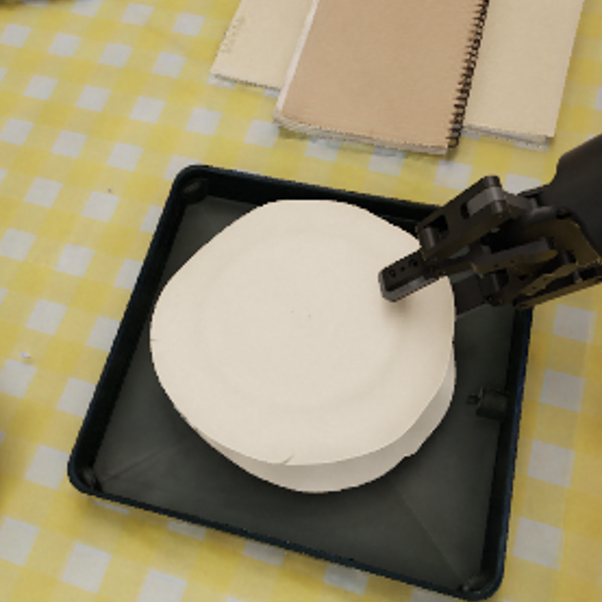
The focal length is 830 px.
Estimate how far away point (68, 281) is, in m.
0.67
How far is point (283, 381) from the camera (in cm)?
52.9
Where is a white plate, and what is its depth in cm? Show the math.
Pixel: (298, 292)
Edges: (206, 436), (408, 234)
Size in the image = sqrt((408 - 206)^2 + (436 - 234)^2) = 286 px
Real size ≈ 20.1 cm
Depth = focal length * real size / size in the image = 830 * 20.1 / 286 = 58.3 cm
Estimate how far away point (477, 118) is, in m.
0.69
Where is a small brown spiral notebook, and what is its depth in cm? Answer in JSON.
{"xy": [374, 18], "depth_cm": 74.6}
